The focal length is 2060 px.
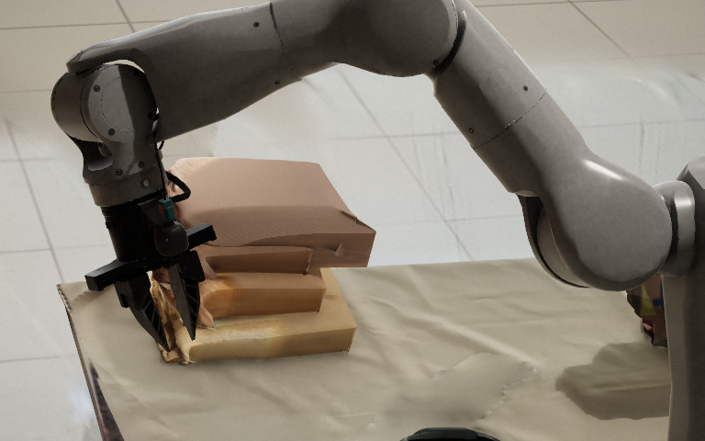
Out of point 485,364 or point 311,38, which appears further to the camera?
point 485,364

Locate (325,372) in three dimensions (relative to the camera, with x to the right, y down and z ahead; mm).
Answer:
(-35, 198, 2692)

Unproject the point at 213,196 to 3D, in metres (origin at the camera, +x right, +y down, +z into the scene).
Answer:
(-0.181, -0.032, 2.679)

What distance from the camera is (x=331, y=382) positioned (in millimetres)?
2670

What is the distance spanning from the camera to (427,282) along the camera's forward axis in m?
2.935

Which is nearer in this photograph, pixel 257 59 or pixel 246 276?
pixel 257 59

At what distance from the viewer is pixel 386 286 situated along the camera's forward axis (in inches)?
114.85

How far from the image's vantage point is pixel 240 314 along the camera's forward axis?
2712 mm

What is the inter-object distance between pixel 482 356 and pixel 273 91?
847 millimetres

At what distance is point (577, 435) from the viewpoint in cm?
258.9

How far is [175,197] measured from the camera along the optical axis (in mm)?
2084

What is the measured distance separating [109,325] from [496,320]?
53.0cm

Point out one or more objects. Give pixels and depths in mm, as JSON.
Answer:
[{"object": "brown folded cloth", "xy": [267, 255], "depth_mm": 2684}, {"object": "tan-brown folded cloth", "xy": [280, 297], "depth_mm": 2706}]

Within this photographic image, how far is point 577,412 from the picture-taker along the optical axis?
2642 millimetres

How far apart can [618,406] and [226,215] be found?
0.562m

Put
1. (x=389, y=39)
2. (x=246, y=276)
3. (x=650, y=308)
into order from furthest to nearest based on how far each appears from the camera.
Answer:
(x=246, y=276) > (x=650, y=308) > (x=389, y=39)

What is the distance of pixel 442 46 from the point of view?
6.385 ft

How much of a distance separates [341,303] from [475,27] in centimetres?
86.3
